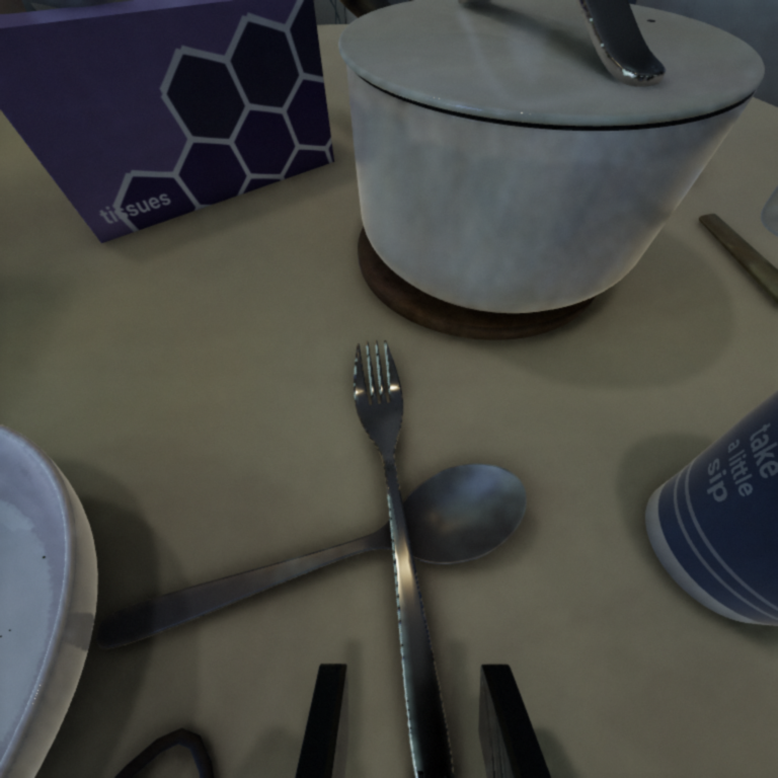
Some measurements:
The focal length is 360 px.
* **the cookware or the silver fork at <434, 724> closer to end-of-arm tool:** The silver fork.
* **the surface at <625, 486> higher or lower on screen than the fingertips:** Higher.
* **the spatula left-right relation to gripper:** Right.
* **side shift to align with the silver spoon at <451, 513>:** Right by 0.023 meters.
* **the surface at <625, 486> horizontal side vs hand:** Right.
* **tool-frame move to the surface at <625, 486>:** Right by 0.112 meters, then up by 0.017 meters, then forward by 0.093 meters.
